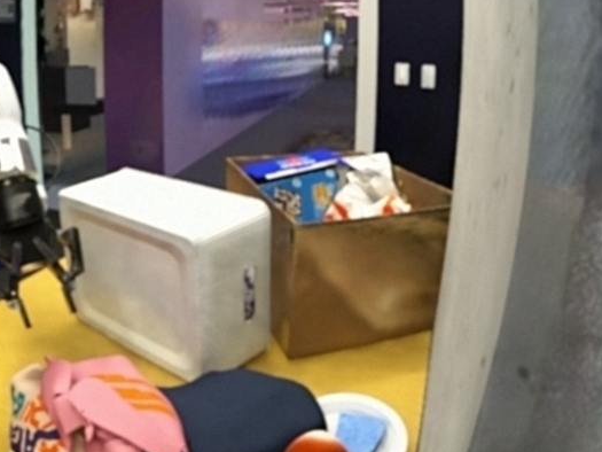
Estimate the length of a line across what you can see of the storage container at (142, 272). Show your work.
Actual size ~ 34.7 cm
Edges: (164, 178), (164, 370)
Size in pixels = 370 - 178 = 192 px
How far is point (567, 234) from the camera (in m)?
0.180
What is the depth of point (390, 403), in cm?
77.1
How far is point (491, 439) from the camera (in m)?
0.214
